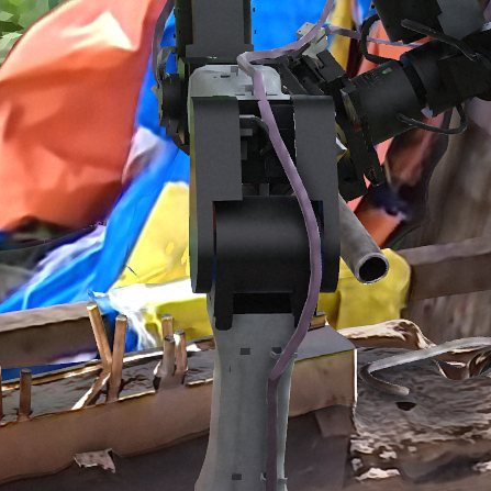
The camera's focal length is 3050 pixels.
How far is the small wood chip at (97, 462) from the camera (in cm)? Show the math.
Actual span ≈ 2.7 cm
Opposite edges: (79, 465), (112, 460)
Span in the image = √((112 − 79)² + (465 − 460)²) = 33 px
Depth = focal length × actual span / span in the image = 3050 × 2.7 / 33 = 249.5 cm
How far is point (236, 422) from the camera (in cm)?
199.7
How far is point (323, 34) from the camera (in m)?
2.501
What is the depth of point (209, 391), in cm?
240.0
